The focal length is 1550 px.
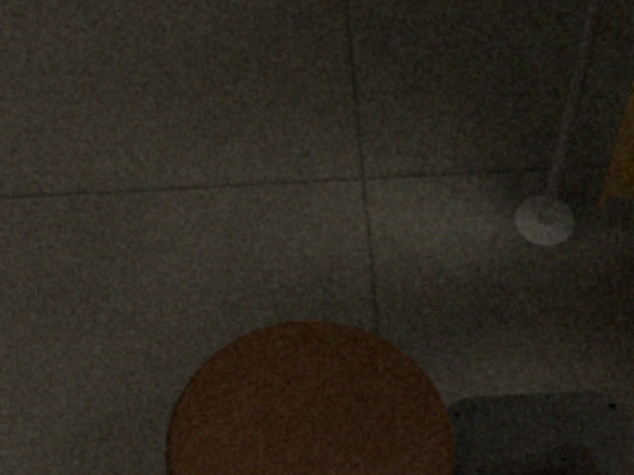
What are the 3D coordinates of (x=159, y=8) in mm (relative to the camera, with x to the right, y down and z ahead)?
(-260, -379, 2568)

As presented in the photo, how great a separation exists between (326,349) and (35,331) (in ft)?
2.228

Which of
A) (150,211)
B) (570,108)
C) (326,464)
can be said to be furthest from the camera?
(150,211)

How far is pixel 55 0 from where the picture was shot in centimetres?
257.5

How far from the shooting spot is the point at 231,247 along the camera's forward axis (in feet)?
7.631

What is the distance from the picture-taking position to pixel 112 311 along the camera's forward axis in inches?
89.28

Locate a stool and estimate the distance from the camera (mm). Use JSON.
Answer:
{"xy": [359, 437], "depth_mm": 1659}

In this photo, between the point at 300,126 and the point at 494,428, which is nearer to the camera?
the point at 494,428

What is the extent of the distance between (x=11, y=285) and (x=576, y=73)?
88.0cm

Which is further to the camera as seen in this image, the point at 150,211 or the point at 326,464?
the point at 150,211

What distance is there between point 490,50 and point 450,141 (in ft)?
0.639

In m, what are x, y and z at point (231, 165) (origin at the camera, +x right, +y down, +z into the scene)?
(-0.133, -0.112, 2.404)

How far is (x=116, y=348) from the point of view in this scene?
223.6 cm

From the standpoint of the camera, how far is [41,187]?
2.381 meters

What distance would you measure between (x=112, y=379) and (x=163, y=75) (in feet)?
1.790

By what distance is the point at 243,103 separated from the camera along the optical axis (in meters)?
2.466

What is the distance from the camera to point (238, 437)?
65.30 inches

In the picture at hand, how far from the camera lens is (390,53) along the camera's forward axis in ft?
8.265
